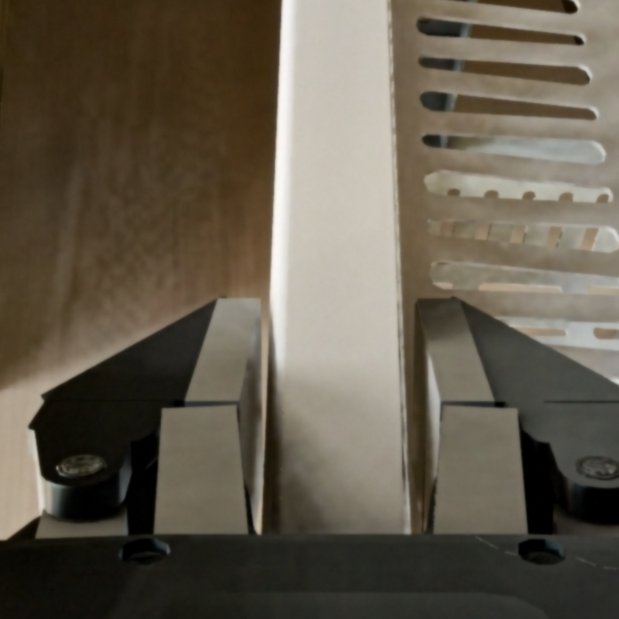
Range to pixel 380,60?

approximately 16.2 cm

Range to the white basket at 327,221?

approximately 14.7 cm

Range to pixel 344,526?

approximately 12.6 cm

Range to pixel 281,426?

approximately 13.2 cm

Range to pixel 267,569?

approximately 6.7 cm

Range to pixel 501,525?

approximately 9.8 cm

